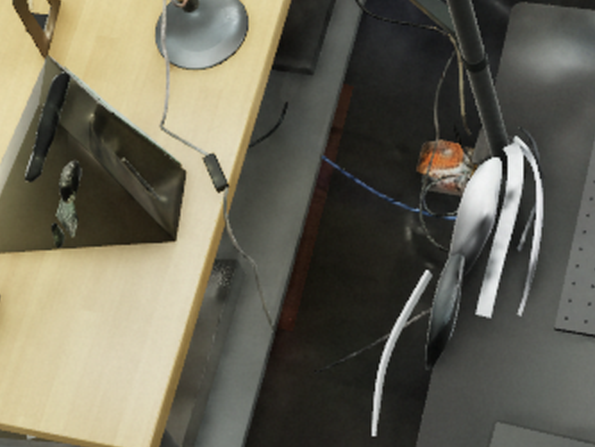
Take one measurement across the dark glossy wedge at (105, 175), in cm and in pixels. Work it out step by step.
Actual size ~ 26.2 cm
Edge pixels: (4, 153), (183, 193)
Apparent size = sqrt((183 - 4)**2 + (193 - 153)**2) = 183 px
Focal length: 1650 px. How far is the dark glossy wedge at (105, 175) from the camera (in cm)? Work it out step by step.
Depth = focal length * actual size / apparent size = 1650 * 26.2 / 183 = 236.2 cm
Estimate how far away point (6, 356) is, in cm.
232.2
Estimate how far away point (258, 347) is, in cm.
293.8
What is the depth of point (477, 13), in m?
3.270
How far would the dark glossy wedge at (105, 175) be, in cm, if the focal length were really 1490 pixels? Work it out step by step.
Depth = focal length * actual size / apparent size = 1490 * 26.2 / 183 = 213.3 cm
